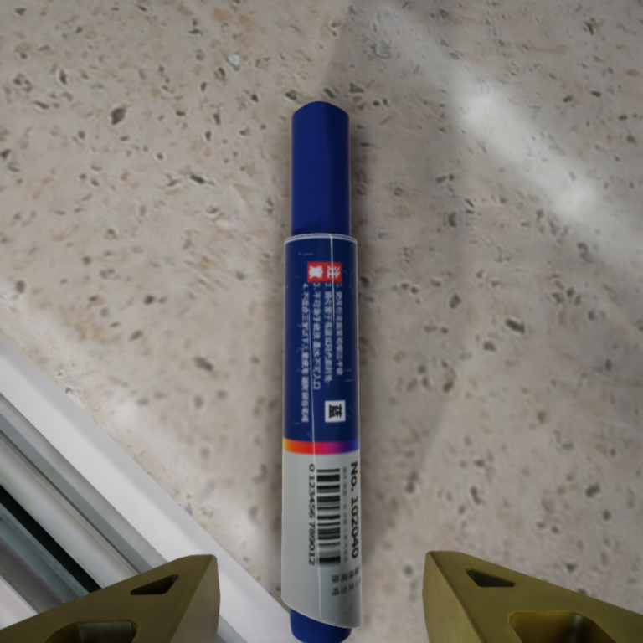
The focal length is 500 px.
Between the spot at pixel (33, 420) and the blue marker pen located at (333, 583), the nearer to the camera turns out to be the blue marker pen located at (333, 583).
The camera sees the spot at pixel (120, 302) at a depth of 0.135 meters.
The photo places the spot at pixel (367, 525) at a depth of 0.133 meters.
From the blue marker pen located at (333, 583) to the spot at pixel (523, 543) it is 0.055 meters.
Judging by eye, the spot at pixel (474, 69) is 0.140 meters from the camera.
